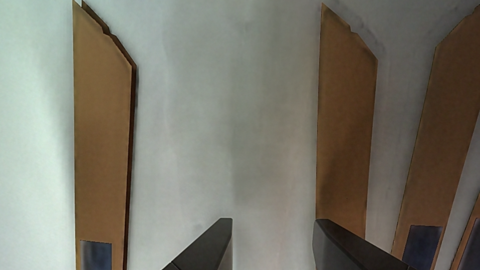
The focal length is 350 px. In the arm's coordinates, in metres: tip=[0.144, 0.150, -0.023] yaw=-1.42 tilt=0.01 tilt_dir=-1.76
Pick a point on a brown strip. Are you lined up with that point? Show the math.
Brown strip: at (339, 138)
Spot straight below the gripper: (268, 214)
Offset right in the image ≈ 0.020 m
Offset up in the image ≈ 0.028 m
Image right, in the arm's axes = (cos(yaw), sin(yaw)) = (cos(-1.42), sin(-1.42)) = (0.150, -0.989)
Image up, in the arm's axes = (-sin(yaw), cos(yaw)) = (0.989, 0.150)
Move = offset right × image right + offset up × image up = 0.020 × (0.150, -0.989) + 0.028 × (0.989, 0.150) = (0.031, -0.016) m
New position = tip + move = (0.144, 0.150) + (0.031, -0.016) = (0.175, 0.134) m
Distance to move = √(0.031² + (-0.016)²) = 0.035 m
Lined up (within 0.02 m)? 0.035 ≥ 0.02, so no
